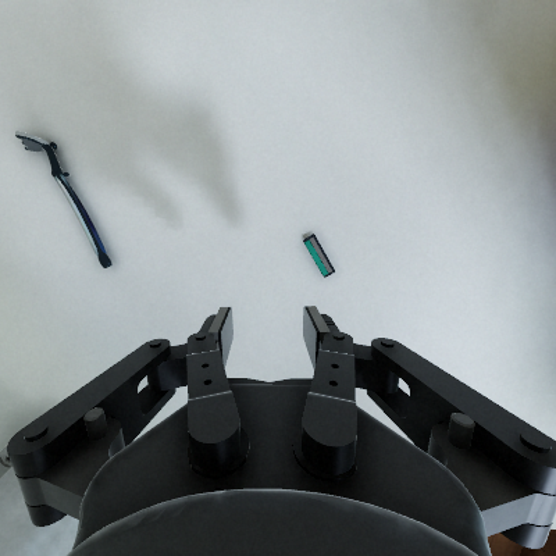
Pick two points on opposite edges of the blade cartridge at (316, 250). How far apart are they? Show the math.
Actual size ≈ 3.9 cm
Edge pixels: (308, 236), (330, 275)
Size in the image = √((330 - 308)² + (275 - 236)²) = 45 px
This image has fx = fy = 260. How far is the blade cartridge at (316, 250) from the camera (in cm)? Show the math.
Distance from the camera = focal length × actual size / size in the image = 260 × 3.9 / 45 = 22.5 cm
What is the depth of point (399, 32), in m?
0.18
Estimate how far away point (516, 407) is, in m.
0.25
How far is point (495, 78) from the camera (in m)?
0.18
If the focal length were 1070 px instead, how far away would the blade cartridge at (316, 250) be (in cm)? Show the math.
Distance from the camera = focal length × actual size / size in the image = 1070 × 3.9 / 45 = 92.7 cm
